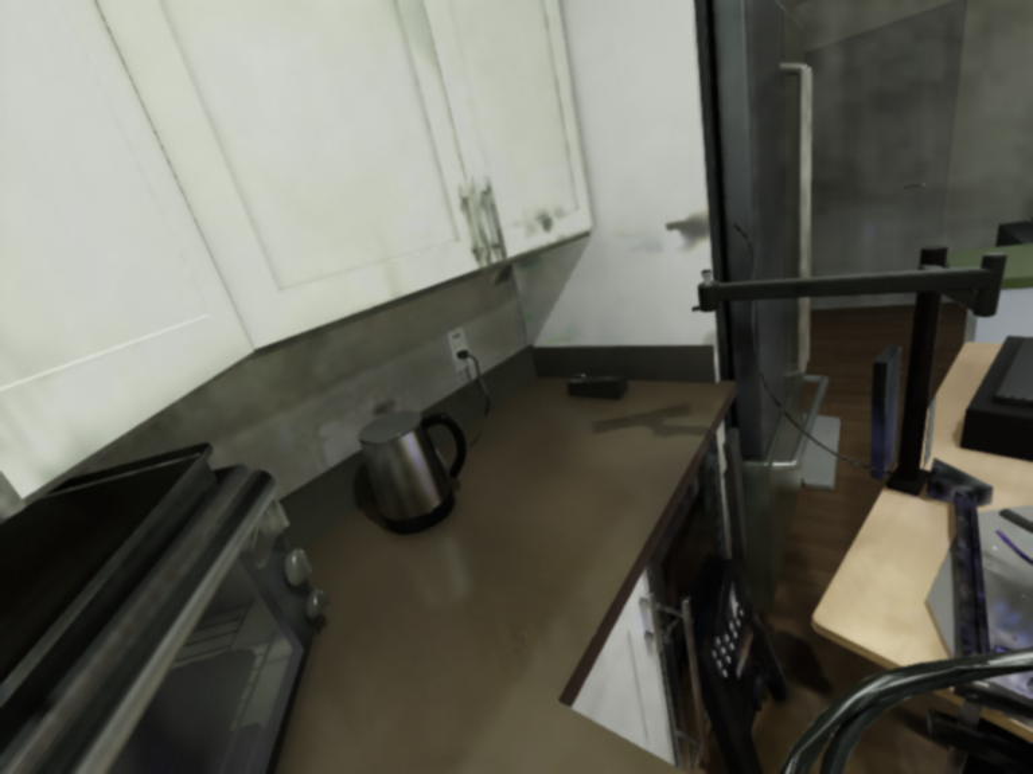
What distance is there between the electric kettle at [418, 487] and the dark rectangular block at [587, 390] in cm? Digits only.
60.1
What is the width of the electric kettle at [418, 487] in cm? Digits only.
19.2
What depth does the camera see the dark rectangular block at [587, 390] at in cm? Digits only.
127.5
